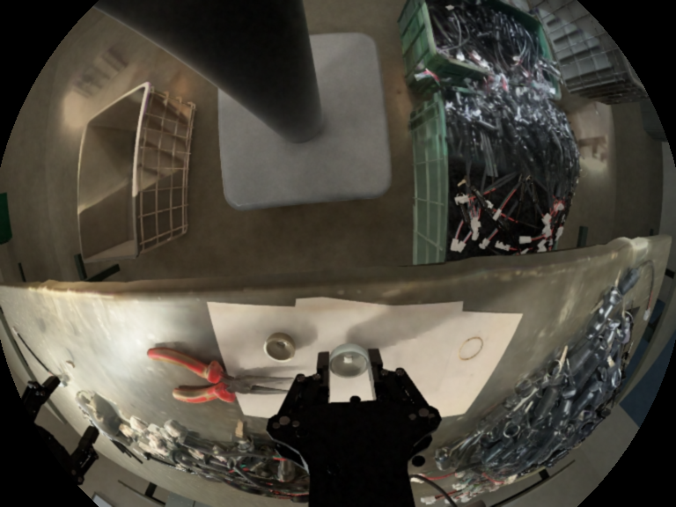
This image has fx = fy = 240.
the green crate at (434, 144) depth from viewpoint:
637 millimetres.
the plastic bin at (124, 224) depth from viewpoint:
848 millimetres.
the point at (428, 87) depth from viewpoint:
718 millimetres.
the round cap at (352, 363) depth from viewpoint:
170 millimetres.
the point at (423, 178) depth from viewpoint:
765 millimetres.
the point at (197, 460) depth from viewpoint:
235 millimetres.
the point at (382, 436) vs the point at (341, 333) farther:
The point at (341, 333).
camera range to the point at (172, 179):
722 millimetres.
